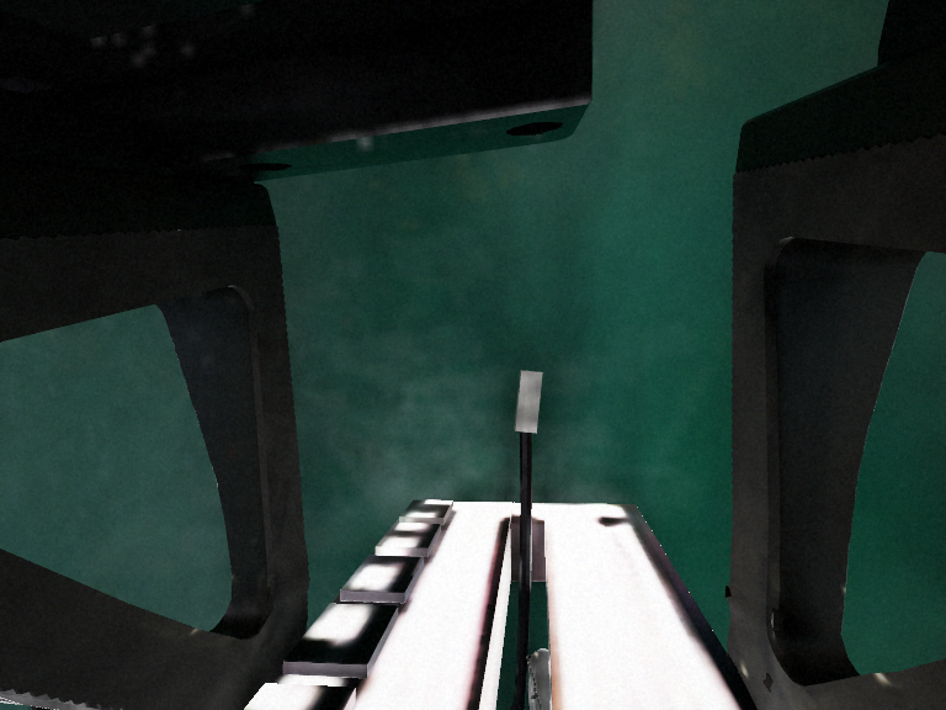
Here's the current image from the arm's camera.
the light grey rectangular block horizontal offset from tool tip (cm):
right 0.7
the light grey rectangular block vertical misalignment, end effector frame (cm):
up 5.4
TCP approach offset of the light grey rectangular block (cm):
3.0
